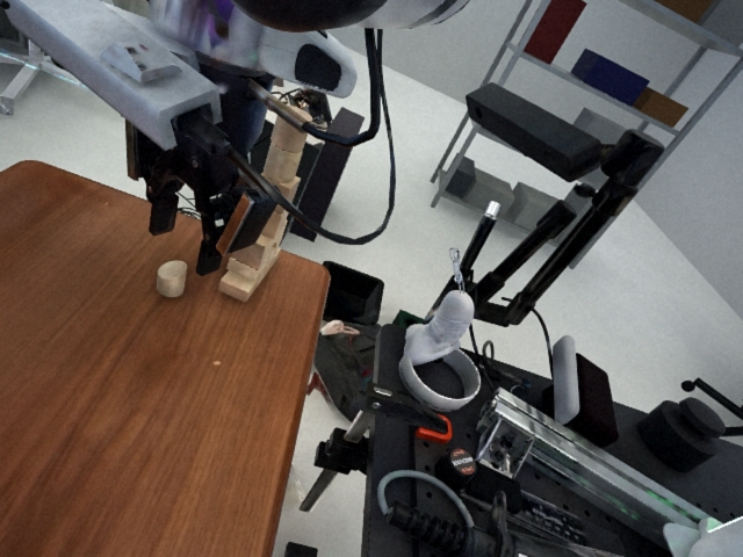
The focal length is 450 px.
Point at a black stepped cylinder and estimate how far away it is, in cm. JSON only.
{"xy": [677, 439], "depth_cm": 56.3}
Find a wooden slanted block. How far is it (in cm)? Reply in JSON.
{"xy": [237, 284], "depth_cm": 43.4}
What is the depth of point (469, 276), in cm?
53.9
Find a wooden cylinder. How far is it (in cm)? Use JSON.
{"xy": [168, 270], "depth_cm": 40.0}
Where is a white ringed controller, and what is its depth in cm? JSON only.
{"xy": [457, 312], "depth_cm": 47.3}
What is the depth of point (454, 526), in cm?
35.6
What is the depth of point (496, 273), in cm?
50.4
